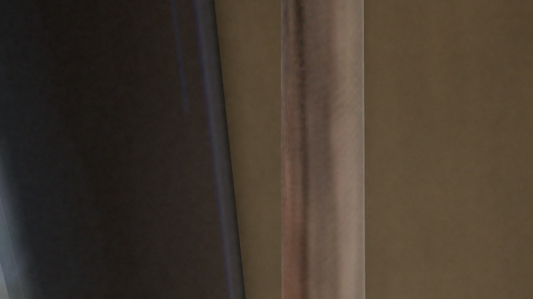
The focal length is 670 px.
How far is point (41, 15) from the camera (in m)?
0.084
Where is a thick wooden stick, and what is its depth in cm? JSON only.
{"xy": [326, 91], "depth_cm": 8.3}
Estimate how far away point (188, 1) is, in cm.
15.4
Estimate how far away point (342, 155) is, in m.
0.084
